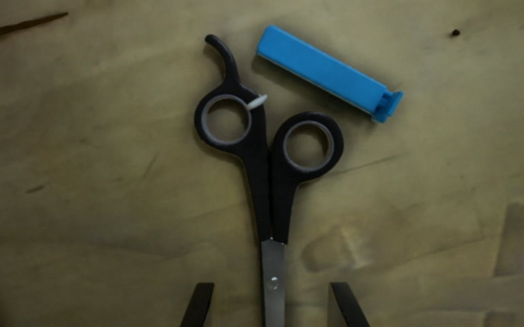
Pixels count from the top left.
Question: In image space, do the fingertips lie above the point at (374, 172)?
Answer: No.

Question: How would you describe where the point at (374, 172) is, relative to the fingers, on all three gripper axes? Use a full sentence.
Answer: You'd move 45 mm to the right, 42 mm up and 36 mm forward.

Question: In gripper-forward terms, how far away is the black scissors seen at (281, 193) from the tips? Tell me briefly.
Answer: 29 mm forward.

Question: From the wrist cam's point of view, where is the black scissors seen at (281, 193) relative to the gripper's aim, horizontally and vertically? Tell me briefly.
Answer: Approximately 5 mm to the right and 34 mm up.

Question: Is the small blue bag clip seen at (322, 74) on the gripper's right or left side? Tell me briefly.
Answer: Right, I think.

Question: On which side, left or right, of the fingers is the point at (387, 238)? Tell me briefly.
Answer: Right, that's it.

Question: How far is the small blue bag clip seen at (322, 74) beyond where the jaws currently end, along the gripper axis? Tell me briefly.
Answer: Estimated 26 mm.

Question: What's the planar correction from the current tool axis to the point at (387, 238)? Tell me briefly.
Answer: You'd move 52 mm to the right and 12 mm up.

